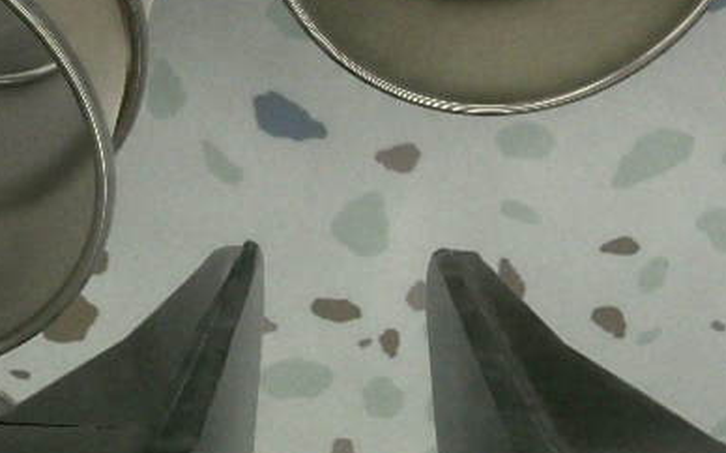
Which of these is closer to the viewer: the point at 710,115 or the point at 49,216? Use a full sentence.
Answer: Weighing the point at 710,115 against the point at 49,216 for camera distance, the nearer is the point at 49,216.
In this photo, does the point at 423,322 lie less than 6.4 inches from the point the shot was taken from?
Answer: No.
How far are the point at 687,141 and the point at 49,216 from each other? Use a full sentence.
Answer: Going straight from the point at 687,141 to the point at 49,216 covers 6.7 inches.
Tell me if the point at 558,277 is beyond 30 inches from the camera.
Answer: No.
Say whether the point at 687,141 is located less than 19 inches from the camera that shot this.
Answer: Yes.
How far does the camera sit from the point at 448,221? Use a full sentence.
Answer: In this image, the depth of the point at 448,221 is roughly 12.9 inches.
